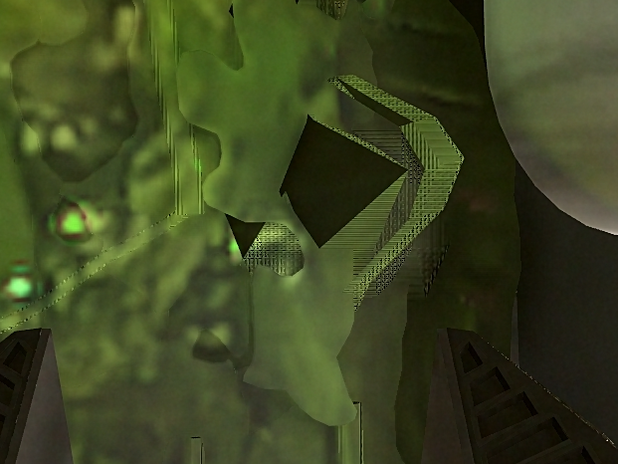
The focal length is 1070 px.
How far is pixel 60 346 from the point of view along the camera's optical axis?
0.748ft

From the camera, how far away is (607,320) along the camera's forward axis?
0.26 meters

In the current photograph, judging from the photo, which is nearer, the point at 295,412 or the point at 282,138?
the point at 282,138

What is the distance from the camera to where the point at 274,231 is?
221 mm

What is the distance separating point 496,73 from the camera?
0.11 m

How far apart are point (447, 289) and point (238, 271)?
0.06 meters

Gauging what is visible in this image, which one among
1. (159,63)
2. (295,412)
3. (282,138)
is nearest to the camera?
(282,138)

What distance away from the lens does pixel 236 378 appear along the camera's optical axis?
24.6 cm

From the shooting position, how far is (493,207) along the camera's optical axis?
26.7 centimetres

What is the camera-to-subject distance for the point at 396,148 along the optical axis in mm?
238

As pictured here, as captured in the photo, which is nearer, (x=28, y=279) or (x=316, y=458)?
(x=28, y=279)

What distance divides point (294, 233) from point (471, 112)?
2.74 inches

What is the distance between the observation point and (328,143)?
187 millimetres

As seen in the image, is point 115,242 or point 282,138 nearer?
point 282,138

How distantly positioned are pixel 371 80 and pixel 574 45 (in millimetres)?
120

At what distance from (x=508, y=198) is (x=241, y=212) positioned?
9.1cm

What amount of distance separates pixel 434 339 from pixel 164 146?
8.7 cm

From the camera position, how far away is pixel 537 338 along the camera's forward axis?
0.28 metres

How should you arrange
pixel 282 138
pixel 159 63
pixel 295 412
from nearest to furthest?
pixel 282 138 → pixel 159 63 → pixel 295 412

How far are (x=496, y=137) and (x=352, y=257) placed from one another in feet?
0.22

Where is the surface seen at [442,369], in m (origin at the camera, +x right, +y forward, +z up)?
(0.016, 0.127, -0.016)

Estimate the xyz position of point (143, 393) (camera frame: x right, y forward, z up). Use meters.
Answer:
(-0.037, 0.236, -0.036)

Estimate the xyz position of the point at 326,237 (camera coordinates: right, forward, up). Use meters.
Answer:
(0.003, 0.202, -0.001)
